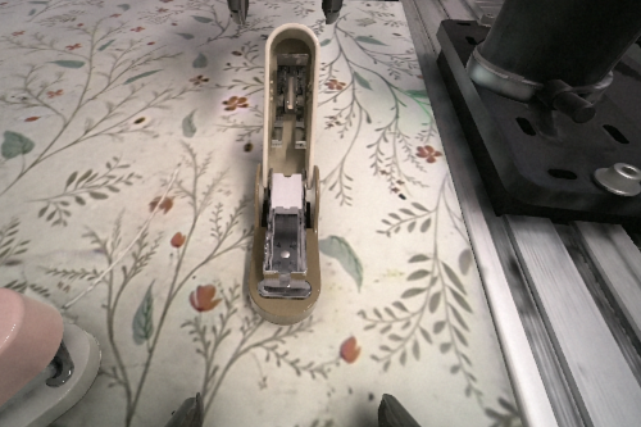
How far from the tips of my gripper is the beige small stapler at column 286, row 218? ~68 mm
Tell me how the hand must move, in its own frame, to be at the surface at column 214, row 62. left by 57 mm, up by 123 mm, forward by 218 mm
how much do we translate the arm in the plane normal to the approach direction to target the surface at column 273, row 191 left by 5 mm, up by 52 mm
how far in front of the tool tip is the surface at column 273, row 191, along the approach ~58 mm
